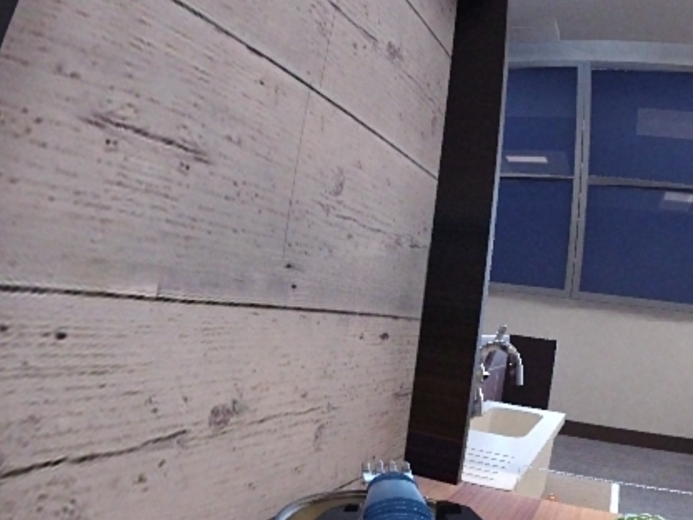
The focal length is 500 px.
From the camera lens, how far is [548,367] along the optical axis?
0.756m

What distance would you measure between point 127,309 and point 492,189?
10.73 inches

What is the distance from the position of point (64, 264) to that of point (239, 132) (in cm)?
9.0

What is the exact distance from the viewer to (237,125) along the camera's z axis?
0.196 meters

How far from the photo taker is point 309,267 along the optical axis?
24.4cm

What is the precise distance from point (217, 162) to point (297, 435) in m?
0.140

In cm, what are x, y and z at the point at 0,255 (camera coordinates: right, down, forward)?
(-9.8, -0.4, 11.8)

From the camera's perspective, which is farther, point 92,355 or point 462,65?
point 462,65

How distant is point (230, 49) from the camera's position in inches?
7.36

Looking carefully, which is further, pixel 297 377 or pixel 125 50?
pixel 297 377

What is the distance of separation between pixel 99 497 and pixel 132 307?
67 mm

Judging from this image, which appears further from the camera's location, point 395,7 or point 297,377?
point 395,7

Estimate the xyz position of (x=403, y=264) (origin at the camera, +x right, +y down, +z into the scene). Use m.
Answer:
(0.039, 0.003, 0.334)

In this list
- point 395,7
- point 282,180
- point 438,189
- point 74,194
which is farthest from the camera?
point 438,189

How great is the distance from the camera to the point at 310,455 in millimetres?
253

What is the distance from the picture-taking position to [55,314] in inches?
5.28

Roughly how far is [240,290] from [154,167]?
65mm

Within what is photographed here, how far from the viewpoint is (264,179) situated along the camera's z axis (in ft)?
0.696

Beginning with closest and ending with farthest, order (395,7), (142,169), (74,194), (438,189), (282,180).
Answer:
1. (74,194)
2. (142,169)
3. (282,180)
4. (395,7)
5. (438,189)

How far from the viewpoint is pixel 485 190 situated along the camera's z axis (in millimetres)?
353

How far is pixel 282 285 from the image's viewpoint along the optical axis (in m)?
0.228

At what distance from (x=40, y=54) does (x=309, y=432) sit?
0.212m

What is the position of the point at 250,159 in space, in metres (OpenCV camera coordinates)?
(-0.040, -0.042, 0.204)
